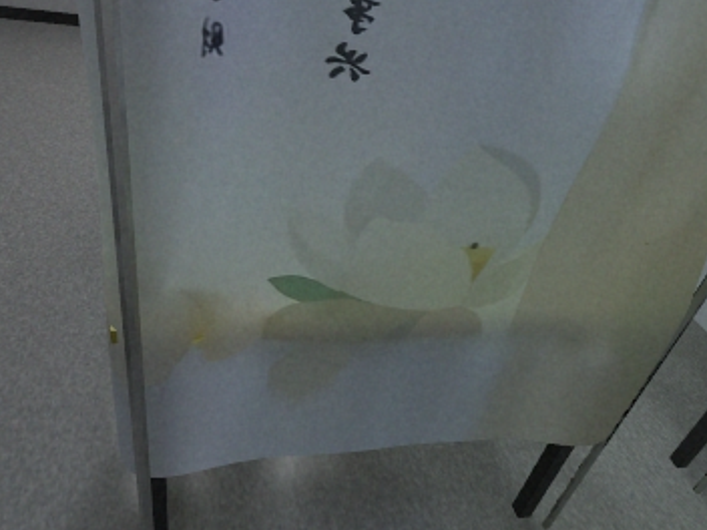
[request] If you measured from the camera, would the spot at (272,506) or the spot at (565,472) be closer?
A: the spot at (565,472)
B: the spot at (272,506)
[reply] B
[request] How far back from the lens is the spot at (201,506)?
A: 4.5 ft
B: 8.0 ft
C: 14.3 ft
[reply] A
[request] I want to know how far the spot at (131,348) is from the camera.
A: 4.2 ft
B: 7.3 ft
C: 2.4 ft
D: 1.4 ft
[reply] C
